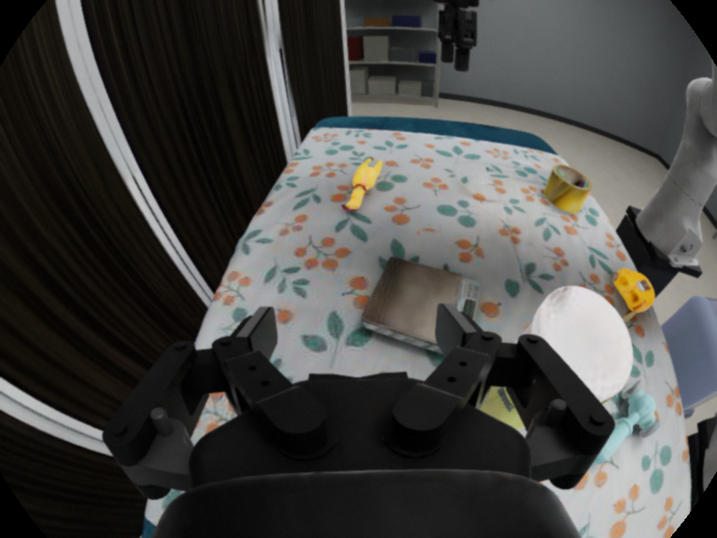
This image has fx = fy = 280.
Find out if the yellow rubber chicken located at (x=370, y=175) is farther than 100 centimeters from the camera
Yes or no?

no

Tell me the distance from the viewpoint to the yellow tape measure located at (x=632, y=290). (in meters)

0.290 meters

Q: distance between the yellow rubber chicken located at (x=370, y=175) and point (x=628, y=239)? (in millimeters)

606 millimeters

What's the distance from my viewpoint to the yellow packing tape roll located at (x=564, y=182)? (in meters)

0.419 meters

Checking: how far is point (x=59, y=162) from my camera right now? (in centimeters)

28.5 centimeters

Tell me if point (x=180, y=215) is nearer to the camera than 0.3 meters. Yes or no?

no

